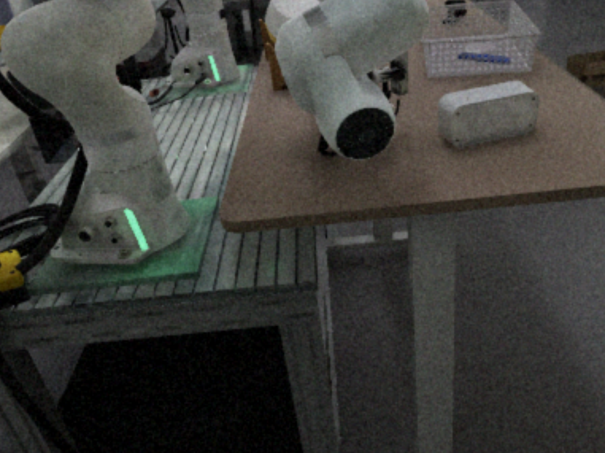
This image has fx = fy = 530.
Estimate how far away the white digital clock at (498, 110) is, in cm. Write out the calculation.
Real size ≈ 14.3 cm
Endpoints: (438, 123), (538, 103)
Apparent size = √((538 - 438)² + (123 - 103)²) = 102 px
Distance = focal length × real size / apparent size = 530 × 14.3 / 102 = 74.3 cm
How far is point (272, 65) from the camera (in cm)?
105.9
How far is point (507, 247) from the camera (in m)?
1.945
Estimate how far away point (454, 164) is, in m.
0.737
